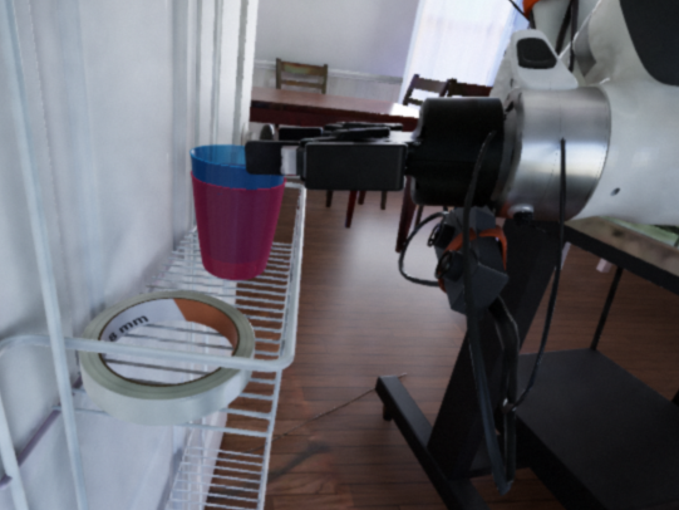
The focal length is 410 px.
From the camera, how far is the spot at pixel <147, 474>?
=> 41.8 centimeters
The tape roll at <208, 390> and the spot at pixel <535, 102>: which one is nearer to the camera?
=> The tape roll at <208, 390>
Which sits closer to the camera, the pink cup at <244, 233> or the spot at pixel <78, 396>, in this frame?
=> The spot at pixel <78, 396>
Please report the distance between the lens and the spot at pixel <38, 50>.
=> 17.2 centimeters
Give the depth of the spot at pixel <11, 371> relative to the camera.
=> 16.6 centimeters
Please tell me the depth of the spot at pixel <367, 330> as seen from the camera.
=> 168.5 centimeters
Give the depth of the spot at pixel <313, 371> relative to the camera.
=> 140.5 centimeters
